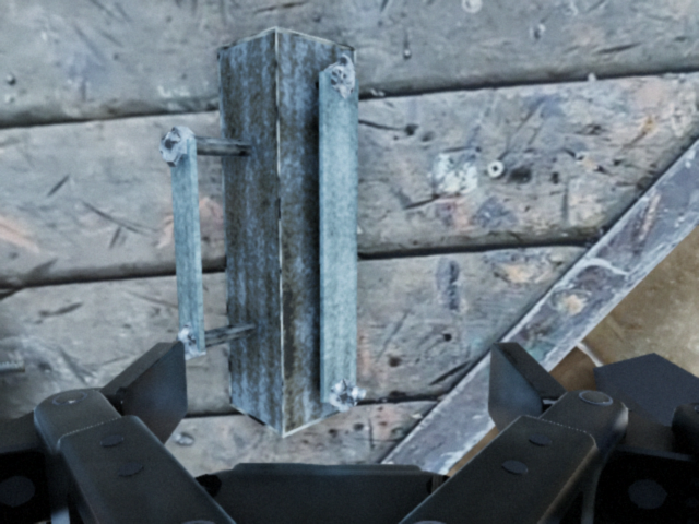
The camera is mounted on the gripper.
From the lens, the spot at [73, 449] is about 7 centimeters away.
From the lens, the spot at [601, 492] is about 9 centimeters away.
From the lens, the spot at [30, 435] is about 9 centimeters away.
